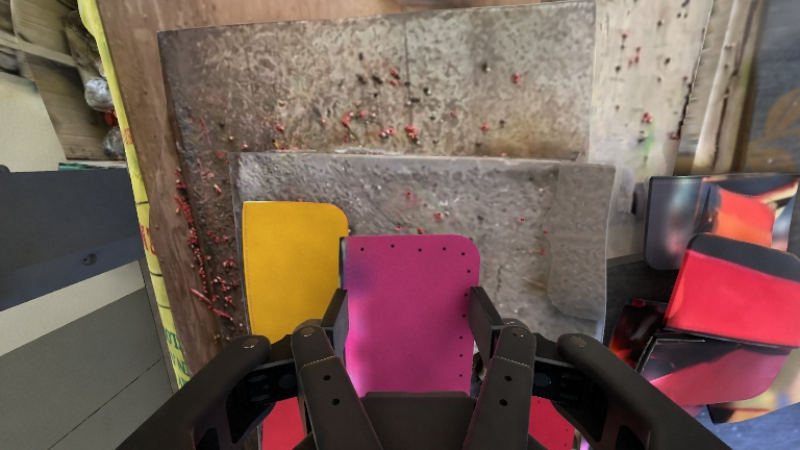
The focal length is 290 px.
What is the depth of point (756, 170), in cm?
22.2
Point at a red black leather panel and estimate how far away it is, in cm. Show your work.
Location: (709, 303)
Edges: (729, 341), (747, 241)
Span in pixels = √((747 − 729)² + (341 − 241)²) = 102 px
Physical span ≈ 7.1 cm
Depth = focal length × physical span / span in pixels = 290 × 7.1 / 102 = 20.2 cm
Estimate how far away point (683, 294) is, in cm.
19.5
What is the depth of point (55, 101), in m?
0.819
